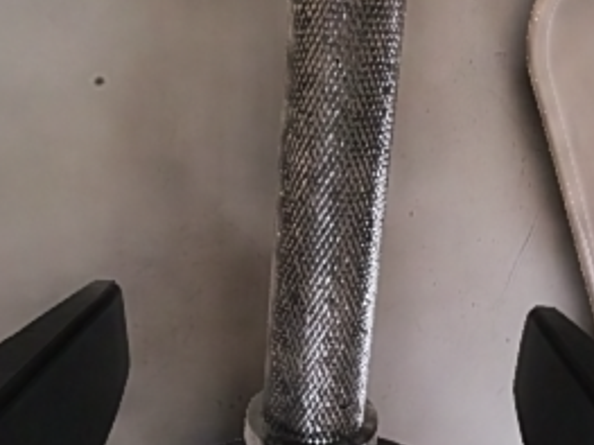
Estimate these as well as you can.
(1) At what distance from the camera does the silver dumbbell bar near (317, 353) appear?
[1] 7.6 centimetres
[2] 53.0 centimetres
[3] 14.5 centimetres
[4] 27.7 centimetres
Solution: [3] 14.5 centimetres
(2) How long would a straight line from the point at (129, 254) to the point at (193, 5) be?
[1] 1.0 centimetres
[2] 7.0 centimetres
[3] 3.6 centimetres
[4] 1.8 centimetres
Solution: [2] 7.0 centimetres
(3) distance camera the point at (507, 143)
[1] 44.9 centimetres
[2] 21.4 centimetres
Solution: [2] 21.4 centimetres
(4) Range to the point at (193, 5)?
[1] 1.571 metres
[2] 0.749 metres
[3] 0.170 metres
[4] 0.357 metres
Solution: [3] 0.170 metres
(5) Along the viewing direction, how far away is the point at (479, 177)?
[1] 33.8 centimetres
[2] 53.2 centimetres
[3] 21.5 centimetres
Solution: [3] 21.5 centimetres
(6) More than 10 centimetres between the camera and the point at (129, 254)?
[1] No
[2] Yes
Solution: [2] Yes
